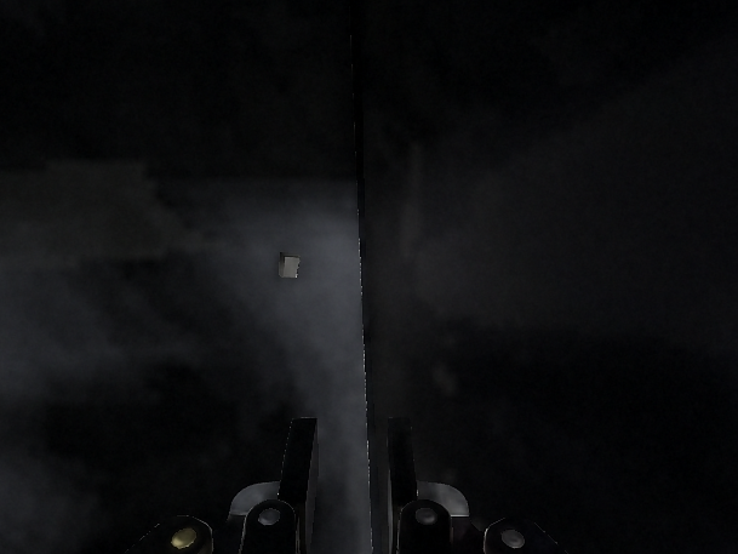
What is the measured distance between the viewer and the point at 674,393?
13.6 centimetres

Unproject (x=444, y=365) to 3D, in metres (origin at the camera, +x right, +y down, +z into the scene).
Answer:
(0.033, 0.038, 0.243)

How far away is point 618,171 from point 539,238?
0.119ft

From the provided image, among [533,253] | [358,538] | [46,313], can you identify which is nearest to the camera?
[533,253]

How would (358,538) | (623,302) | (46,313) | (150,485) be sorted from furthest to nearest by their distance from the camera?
(358,538) > (150,485) > (46,313) > (623,302)

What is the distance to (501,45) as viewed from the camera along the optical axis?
17.6 cm

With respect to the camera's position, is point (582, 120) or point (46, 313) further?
point (46, 313)

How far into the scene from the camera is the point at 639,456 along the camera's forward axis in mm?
150

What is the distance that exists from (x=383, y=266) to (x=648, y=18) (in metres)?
0.176

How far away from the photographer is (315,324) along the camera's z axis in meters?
0.301

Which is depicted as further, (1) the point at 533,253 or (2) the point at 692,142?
(1) the point at 533,253

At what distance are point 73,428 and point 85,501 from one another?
0.134 ft

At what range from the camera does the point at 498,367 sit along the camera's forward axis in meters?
0.205

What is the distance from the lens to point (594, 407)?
0.162 m

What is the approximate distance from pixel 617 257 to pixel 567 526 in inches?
3.75

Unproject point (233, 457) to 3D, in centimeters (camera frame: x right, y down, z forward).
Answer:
(-7.3, 9.8, 30.2)

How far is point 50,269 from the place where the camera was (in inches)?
9.46

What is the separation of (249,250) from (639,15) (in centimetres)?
19.5

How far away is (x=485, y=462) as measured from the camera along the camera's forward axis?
0.226 meters

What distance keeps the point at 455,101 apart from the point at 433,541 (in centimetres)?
14.8

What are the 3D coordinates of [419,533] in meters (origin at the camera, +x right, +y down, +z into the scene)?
(0.011, 0.057, 0.124)

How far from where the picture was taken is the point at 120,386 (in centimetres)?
26.6

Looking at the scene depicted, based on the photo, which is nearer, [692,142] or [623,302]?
[692,142]
